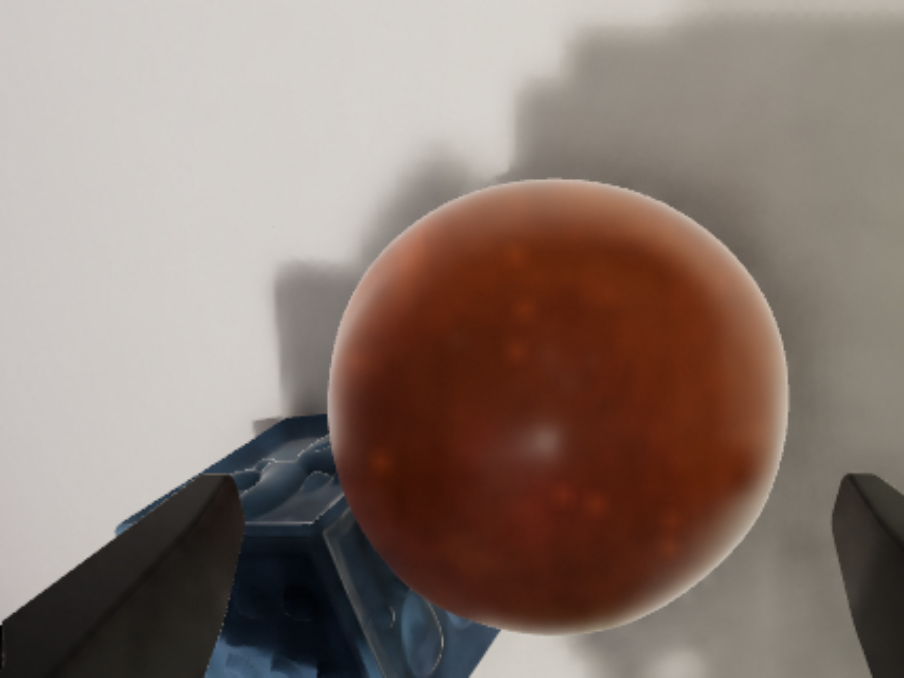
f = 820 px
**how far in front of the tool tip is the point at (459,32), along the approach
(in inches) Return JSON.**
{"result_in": 2.8}

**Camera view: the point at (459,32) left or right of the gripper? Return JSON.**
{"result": "left"}

